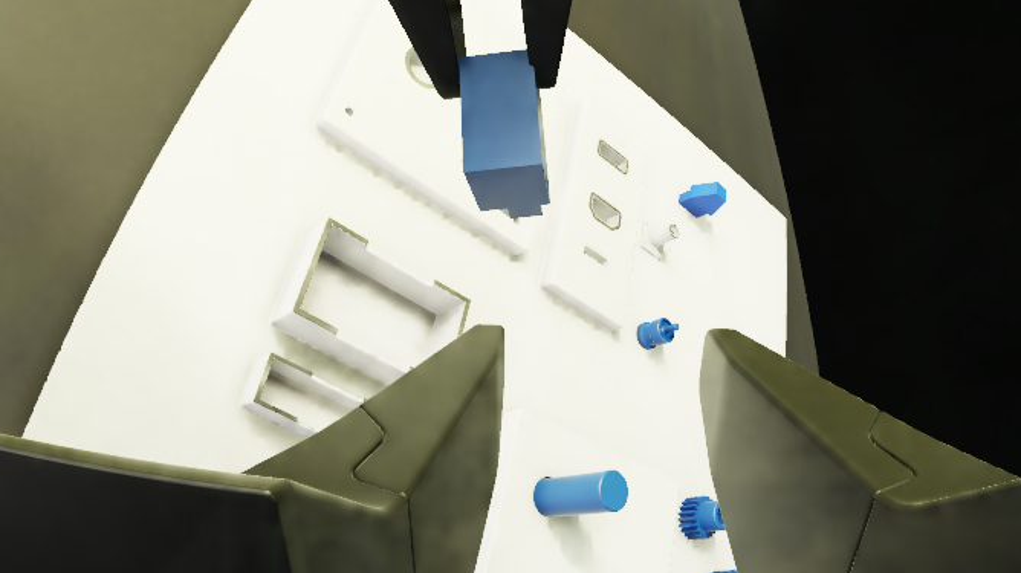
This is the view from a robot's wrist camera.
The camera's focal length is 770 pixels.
I'd like to know the width of the blue rectangular block located at column 500, row 182. Answer in mm.

Roughly 13 mm.

Which is closer to where the photo was taken from, the small blue cylinder located at column 575, row 497 or the blue rectangular block located at column 500, row 182?

That would be the blue rectangular block.

